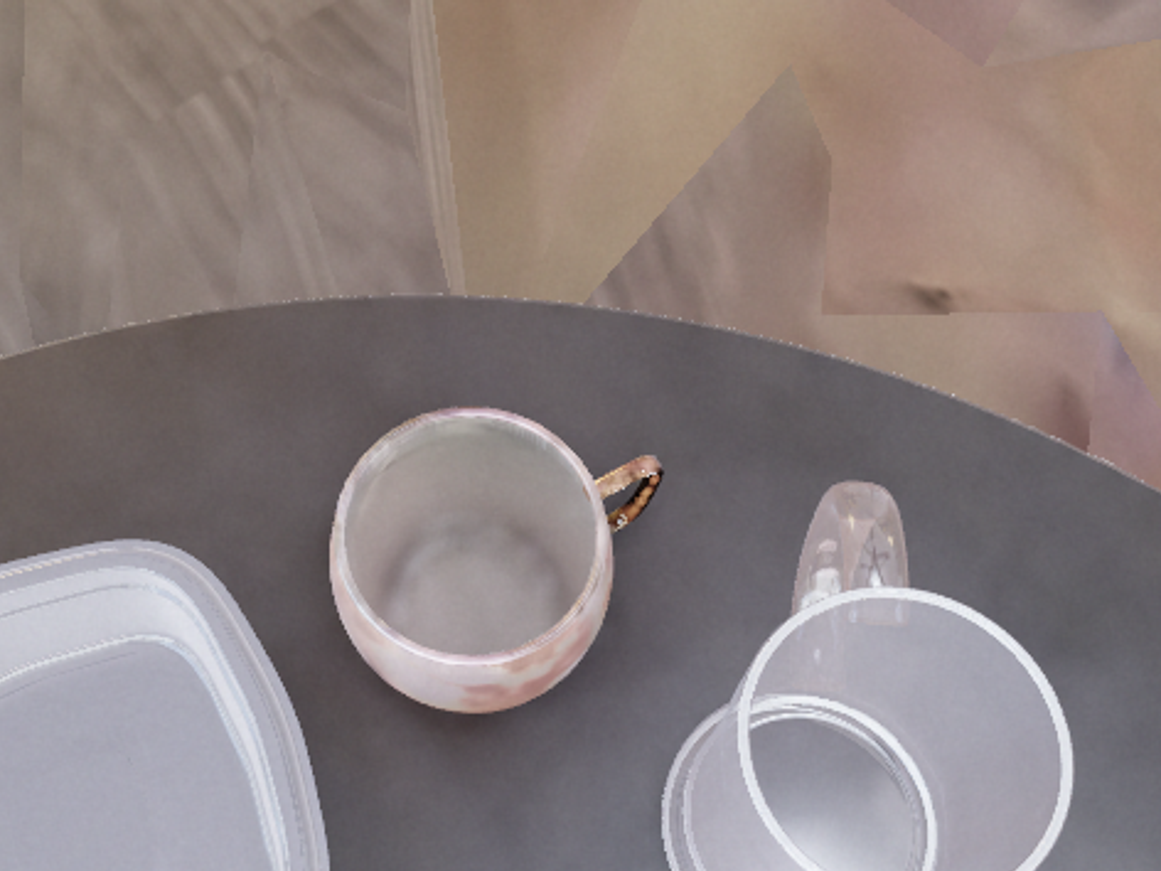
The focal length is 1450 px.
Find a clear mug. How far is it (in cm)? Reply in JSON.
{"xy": [825, 741], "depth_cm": 51.2}
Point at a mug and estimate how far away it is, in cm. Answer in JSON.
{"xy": [468, 572], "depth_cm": 56.0}
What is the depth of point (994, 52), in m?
1.528
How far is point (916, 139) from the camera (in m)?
1.495
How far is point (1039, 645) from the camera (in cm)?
54.0
